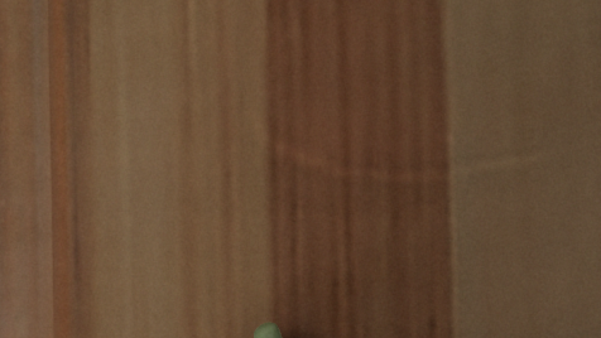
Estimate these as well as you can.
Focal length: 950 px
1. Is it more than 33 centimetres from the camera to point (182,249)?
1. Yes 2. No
2
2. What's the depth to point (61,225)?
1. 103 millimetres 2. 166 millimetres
2
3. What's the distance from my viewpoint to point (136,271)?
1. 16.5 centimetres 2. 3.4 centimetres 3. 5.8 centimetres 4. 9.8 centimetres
1
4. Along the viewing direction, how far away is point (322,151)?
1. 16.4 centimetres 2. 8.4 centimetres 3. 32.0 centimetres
1
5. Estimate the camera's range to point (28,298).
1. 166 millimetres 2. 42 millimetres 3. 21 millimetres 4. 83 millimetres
1
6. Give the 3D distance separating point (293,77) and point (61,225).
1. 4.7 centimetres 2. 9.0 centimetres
1
